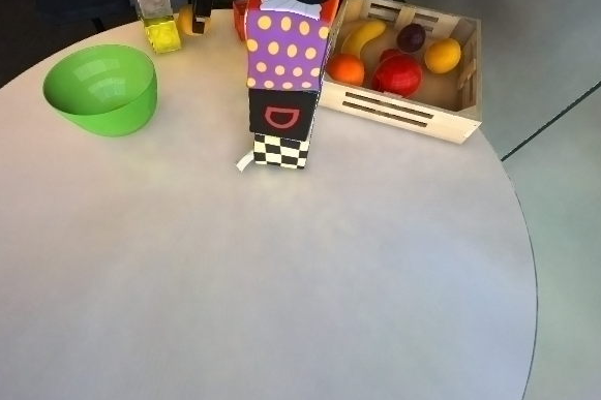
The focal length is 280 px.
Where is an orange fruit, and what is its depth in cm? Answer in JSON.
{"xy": [346, 69], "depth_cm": 46.3}
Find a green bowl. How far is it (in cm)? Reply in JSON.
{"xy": [124, 87], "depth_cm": 49.1}
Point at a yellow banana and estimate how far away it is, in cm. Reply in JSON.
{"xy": [361, 37], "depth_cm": 55.4}
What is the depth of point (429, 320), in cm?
35.0
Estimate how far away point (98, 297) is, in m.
0.348
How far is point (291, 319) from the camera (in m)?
0.344
